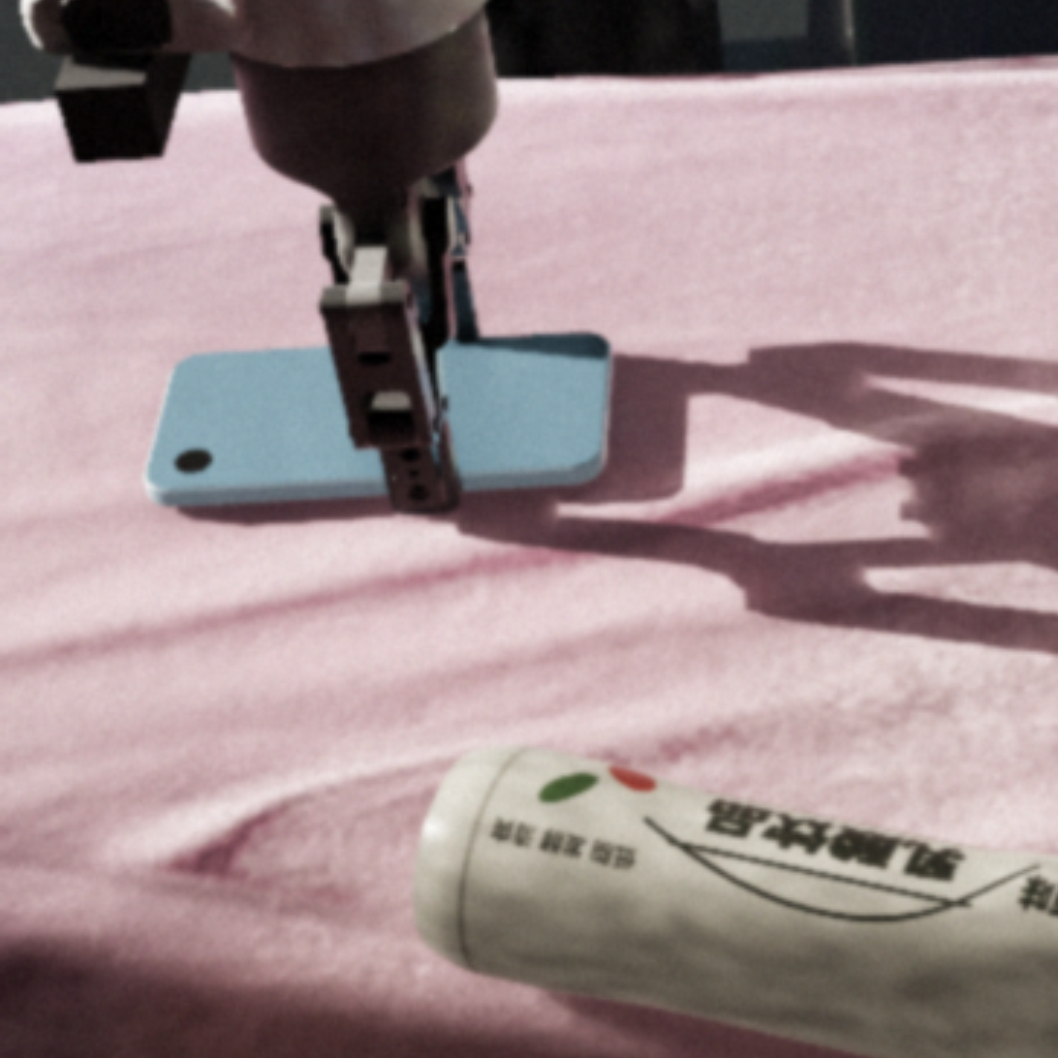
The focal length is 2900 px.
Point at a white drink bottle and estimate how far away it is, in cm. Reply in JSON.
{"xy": [646, 928], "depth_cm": 72.3}
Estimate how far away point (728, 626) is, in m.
0.873
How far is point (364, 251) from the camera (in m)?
0.851
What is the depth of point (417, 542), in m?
0.909
